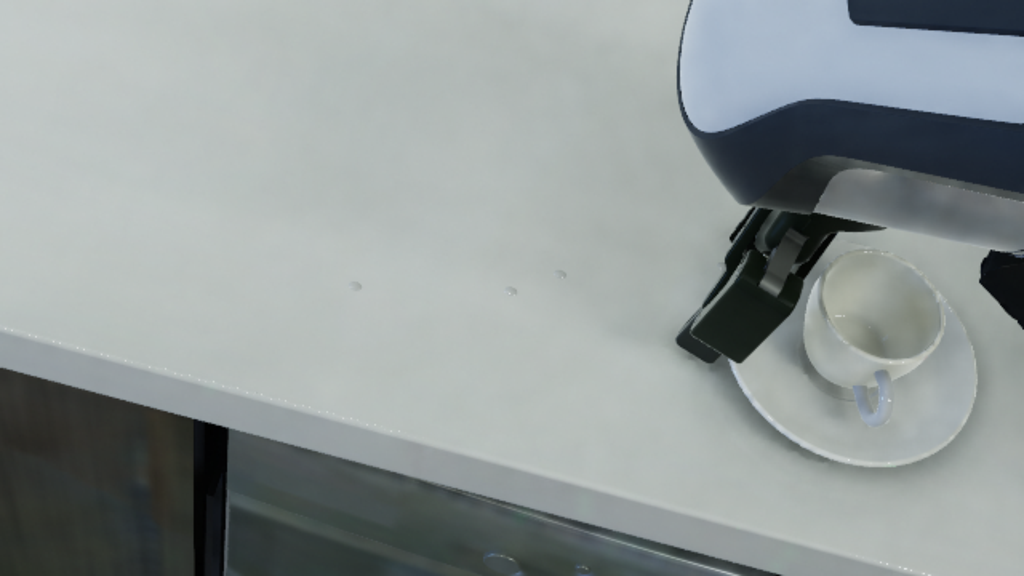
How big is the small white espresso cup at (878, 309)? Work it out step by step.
Physical size ≈ 6.8 cm
Endpoints: (831, 382), (909, 262)
Apparent size = √((909 - 831)² + (382 - 262)²) = 143 px
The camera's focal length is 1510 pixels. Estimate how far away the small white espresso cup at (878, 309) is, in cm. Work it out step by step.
Distance = focal length · physical size / apparent size = 1510 · 6.8 / 143 = 71.8 cm
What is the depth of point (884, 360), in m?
0.69
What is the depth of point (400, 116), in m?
0.79
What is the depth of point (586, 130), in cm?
80.6
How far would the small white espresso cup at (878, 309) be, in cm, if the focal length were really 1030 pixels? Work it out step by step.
Distance = focal length · physical size / apparent size = 1030 · 6.8 / 143 = 49.0 cm
